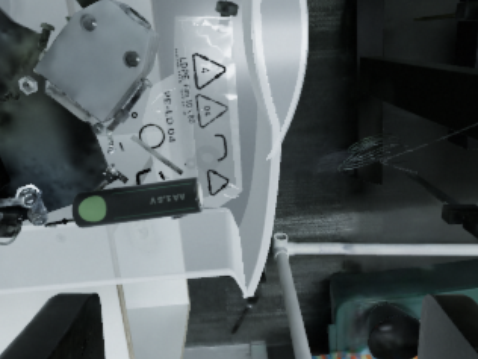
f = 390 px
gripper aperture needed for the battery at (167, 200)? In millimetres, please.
around 14mm
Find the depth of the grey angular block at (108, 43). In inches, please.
around 5in
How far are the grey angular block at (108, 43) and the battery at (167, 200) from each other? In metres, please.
around 0.06m
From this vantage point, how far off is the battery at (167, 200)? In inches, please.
around 6in
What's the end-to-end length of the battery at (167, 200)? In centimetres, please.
around 5cm
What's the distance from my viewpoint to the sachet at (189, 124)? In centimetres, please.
around 15cm
